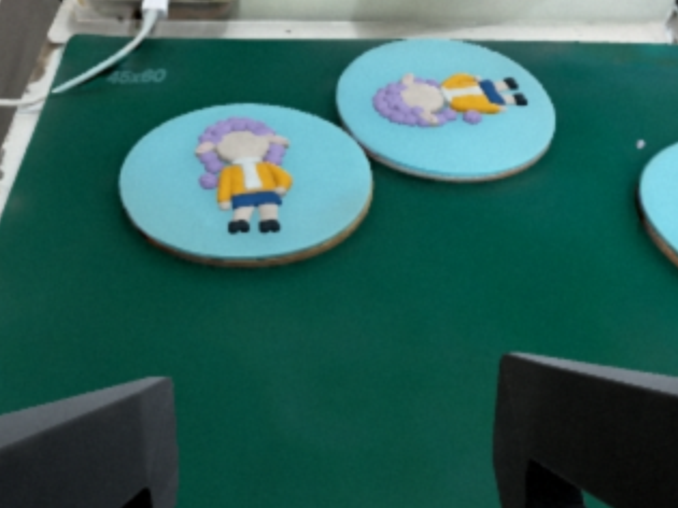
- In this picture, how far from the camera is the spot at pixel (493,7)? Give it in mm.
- 425 mm or so.
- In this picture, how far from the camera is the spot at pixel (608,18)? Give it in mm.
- 435 mm or so.
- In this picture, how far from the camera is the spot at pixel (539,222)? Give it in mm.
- 317 mm or so.
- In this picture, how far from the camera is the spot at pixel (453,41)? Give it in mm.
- 397 mm or so.
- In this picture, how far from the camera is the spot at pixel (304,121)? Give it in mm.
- 345 mm or so.
